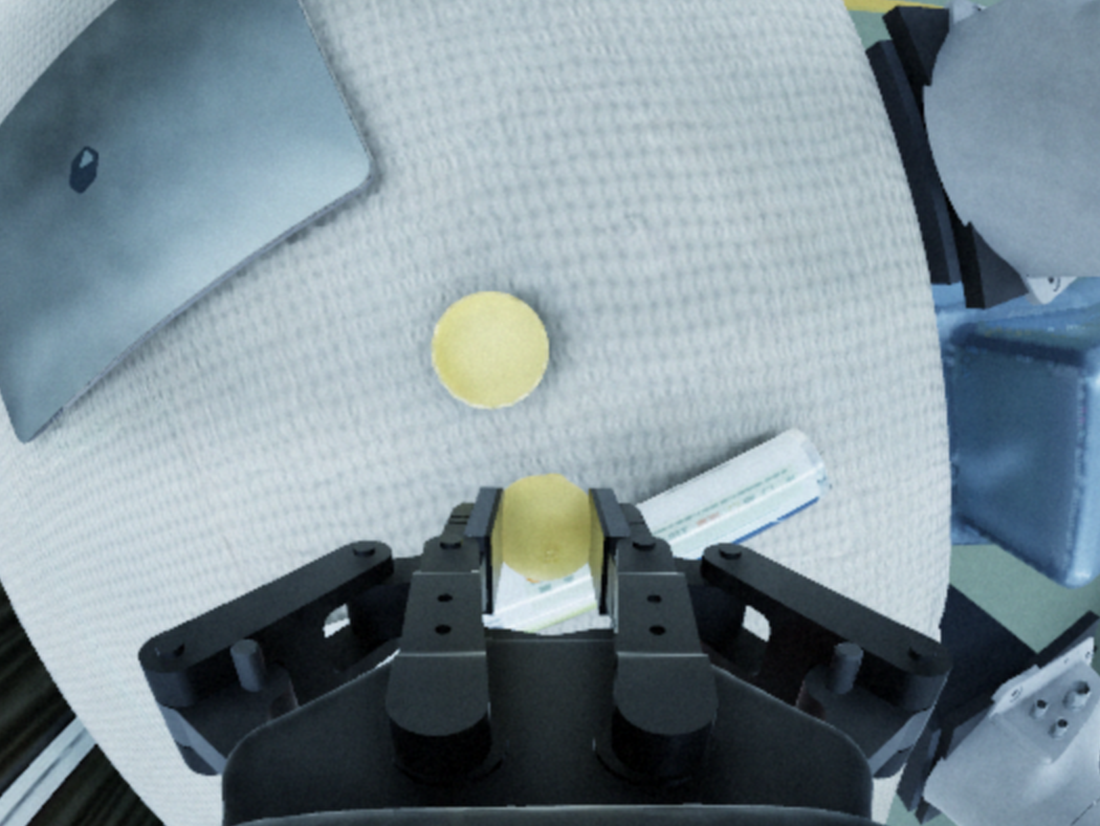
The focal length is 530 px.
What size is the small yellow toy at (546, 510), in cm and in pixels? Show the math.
Actual span: about 3.1 cm
Edge pixels: (546, 473), (546, 580)
Span in pixels = 580 - 473 = 107 px
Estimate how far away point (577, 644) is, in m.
0.076
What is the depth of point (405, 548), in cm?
24.3
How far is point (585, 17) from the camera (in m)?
0.201
